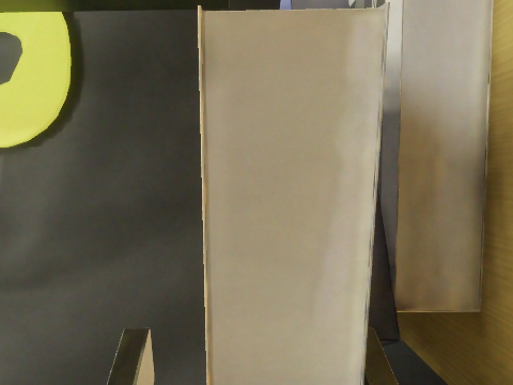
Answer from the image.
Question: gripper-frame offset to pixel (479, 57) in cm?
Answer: right: 9.8; up: 8.1; forward: 7.4

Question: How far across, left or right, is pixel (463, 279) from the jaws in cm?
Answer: right: 9.6

